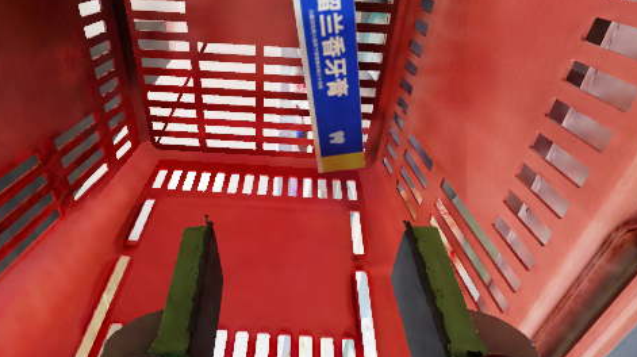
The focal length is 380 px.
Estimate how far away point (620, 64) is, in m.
0.120
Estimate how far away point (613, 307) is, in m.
0.138
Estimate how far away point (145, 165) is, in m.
0.365
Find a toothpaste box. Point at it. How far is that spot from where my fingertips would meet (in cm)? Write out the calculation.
Where the fingertips would meet: pixel (308, 241), depth ~ 11.2 cm
Toothpaste box: pixel (330, 75), depth ~ 27.7 cm
Forward = object depth - fingertip depth = 27.7 - 11.2 = 16.5 cm
Right of the fingertips ~ 2.7 cm
Down from the fingertips ~ -10.9 cm
Distance = sqrt(forward**2 + right**2 + down**2) = sqrt(16.5**2 + 2.7**2 + (-10.9)**2) = 20.0 cm
